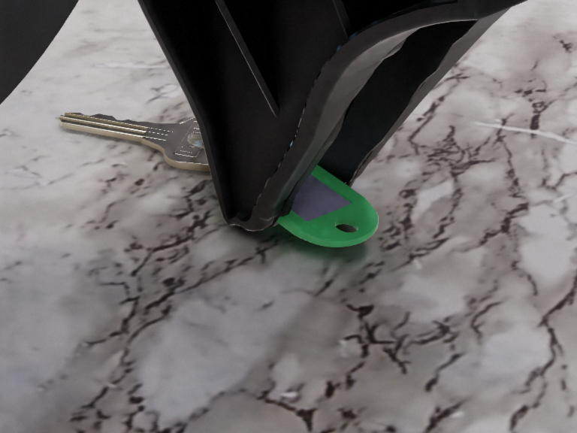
the green key tag at [333, 202] depth estimate (inches):
17.4
the surface at [100, 46] camera range (inches):
20.5
range delta the surface at [187, 105] minus the surface at [463, 4] (inches):
6.2
